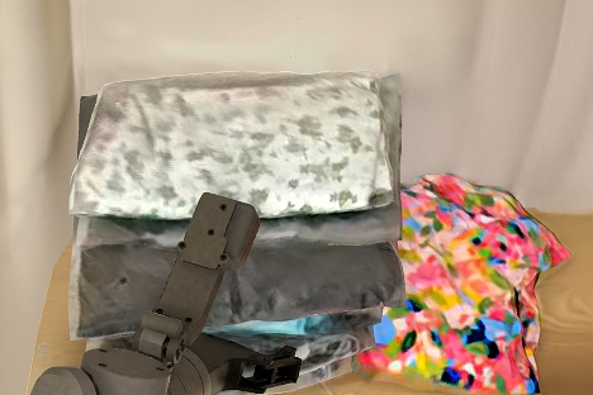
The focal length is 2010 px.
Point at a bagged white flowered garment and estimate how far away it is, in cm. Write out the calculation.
Pixel: (226, 138)
Opposite edges: (82, 147), (388, 142)
Apparent size = sqrt((388 - 82)^2 + (147 - 142)^2) = 306 px
True size: about 26.1 cm
Distance = focal length * true size / apparent size = 2010 * 26.1 / 306 = 171.4 cm
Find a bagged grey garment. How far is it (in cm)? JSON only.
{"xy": [269, 232], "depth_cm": 166.8}
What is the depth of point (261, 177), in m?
1.687
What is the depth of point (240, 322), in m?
1.644
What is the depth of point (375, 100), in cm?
174.0
